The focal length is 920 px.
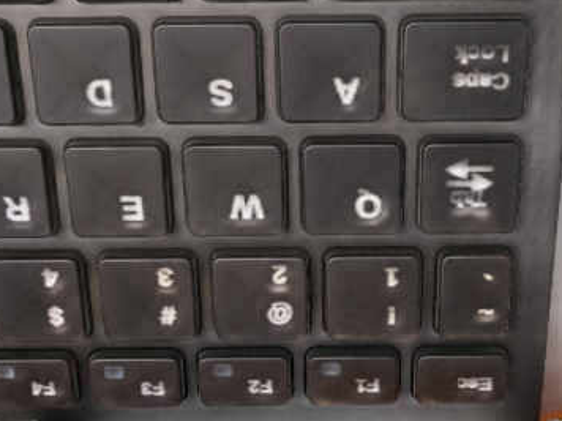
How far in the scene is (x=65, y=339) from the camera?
156 millimetres

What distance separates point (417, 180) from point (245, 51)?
34 mm

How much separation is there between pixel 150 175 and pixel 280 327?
0.03 m

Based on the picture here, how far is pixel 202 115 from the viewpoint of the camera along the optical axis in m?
0.14

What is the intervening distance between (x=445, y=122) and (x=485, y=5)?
19mm

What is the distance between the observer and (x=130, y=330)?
6.08 inches

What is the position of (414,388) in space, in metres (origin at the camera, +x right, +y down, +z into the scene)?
(0.023, 0.031, 0.158)

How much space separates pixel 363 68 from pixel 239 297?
0.140 feet

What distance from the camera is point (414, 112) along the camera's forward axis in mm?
140

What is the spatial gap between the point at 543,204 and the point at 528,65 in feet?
0.07

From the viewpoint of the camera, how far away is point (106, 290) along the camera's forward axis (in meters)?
0.15

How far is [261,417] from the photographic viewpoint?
163 millimetres

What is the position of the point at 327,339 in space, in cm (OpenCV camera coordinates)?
(0.8, 2.2, 15.7)

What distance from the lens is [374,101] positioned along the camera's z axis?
140 mm

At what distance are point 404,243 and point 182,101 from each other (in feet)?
0.14

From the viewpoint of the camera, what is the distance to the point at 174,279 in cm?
15.1

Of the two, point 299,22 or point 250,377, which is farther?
point 250,377

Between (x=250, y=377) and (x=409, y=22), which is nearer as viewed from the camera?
(x=409, y=22)

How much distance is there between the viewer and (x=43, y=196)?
0.15 meters

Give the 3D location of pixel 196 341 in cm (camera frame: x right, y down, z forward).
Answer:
(-1.4, 2.2, 15.8)
